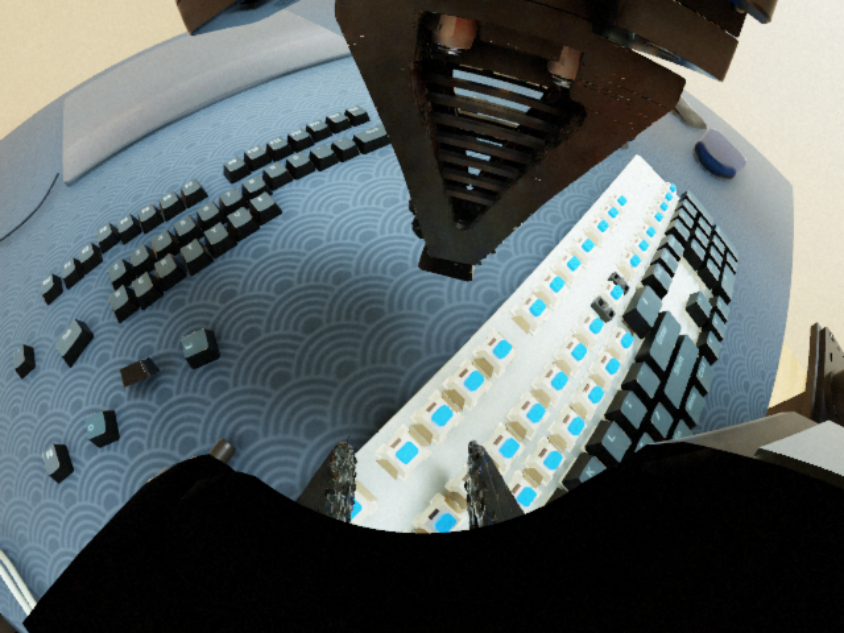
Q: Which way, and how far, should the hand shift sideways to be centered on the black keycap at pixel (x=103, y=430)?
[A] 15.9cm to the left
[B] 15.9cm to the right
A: [A] 15.9cm to the left
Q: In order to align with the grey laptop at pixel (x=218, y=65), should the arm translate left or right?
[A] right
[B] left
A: [B] left
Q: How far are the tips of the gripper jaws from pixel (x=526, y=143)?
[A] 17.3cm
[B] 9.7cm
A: [B] 9.7cm
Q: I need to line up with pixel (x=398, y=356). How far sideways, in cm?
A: 0.8cm to the left
